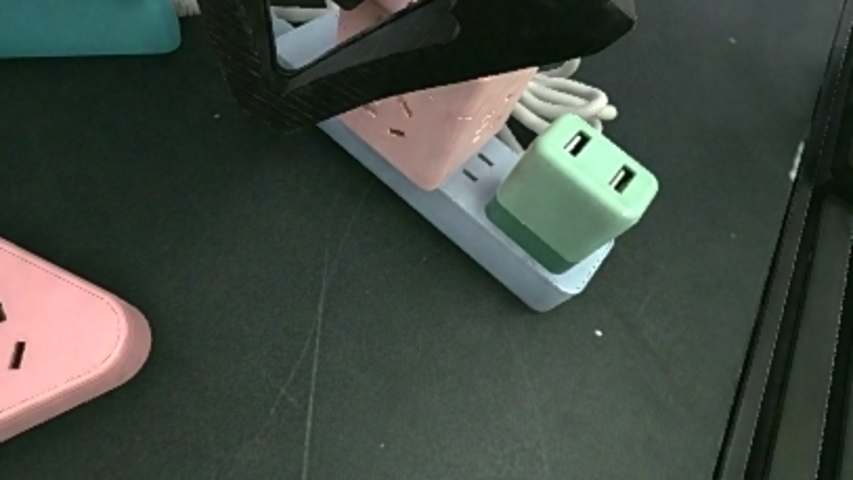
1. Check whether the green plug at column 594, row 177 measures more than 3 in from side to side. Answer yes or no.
No.
